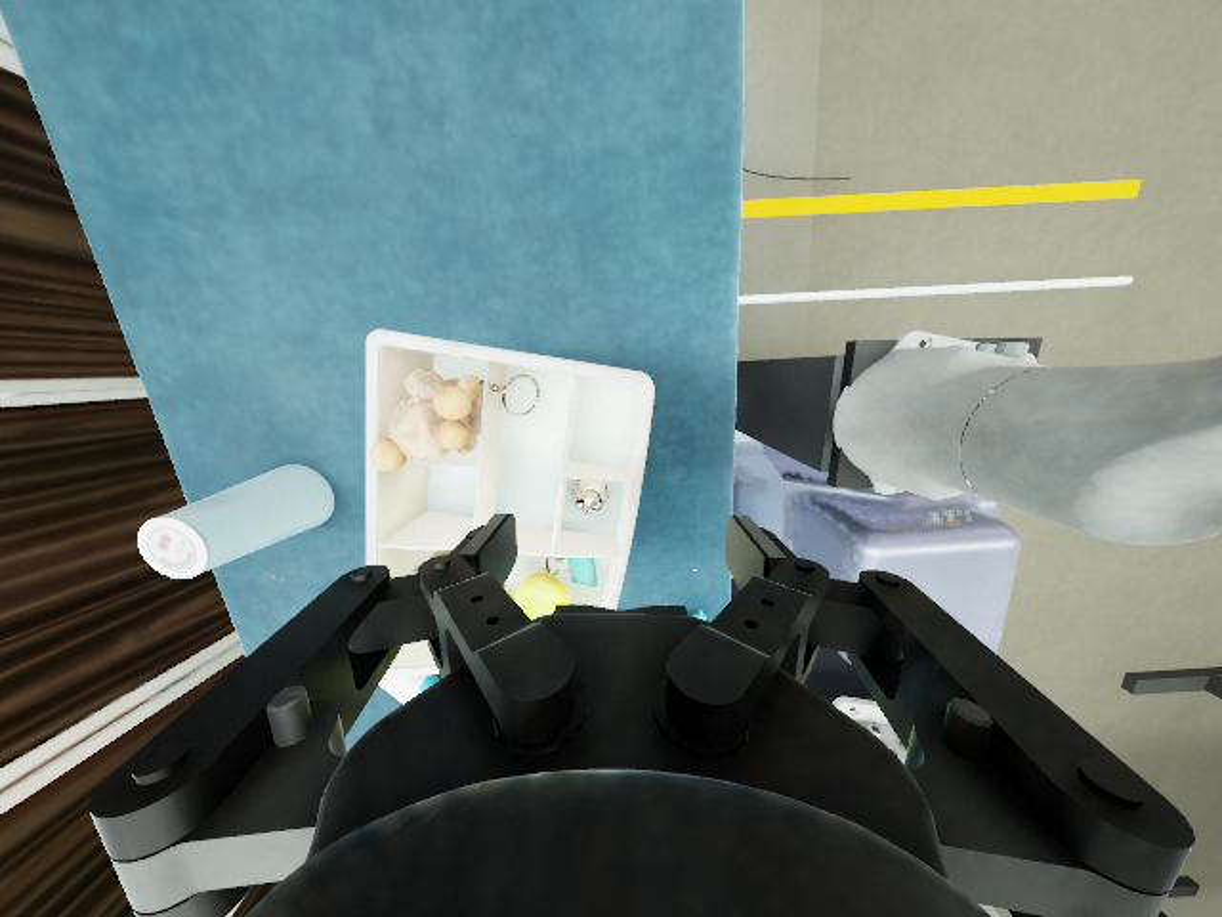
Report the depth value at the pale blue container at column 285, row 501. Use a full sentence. Relative to the camera, the pale blue container at column 285, row 501 sits at a depth of 15.5 inches.
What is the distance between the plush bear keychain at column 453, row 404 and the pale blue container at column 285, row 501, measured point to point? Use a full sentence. A straight line from the plush bear keychain at column 453, row 404 to the pale blue container at column 285, row 501 would be 14.1 inches long.
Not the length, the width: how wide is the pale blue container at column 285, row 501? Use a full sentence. For the pale blue container at column 285, row 501, the width is 2.7 inches.
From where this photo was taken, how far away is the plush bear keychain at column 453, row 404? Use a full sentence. The plush bear keychain at column 453, row 404 sits 7.1 inches from the camera.
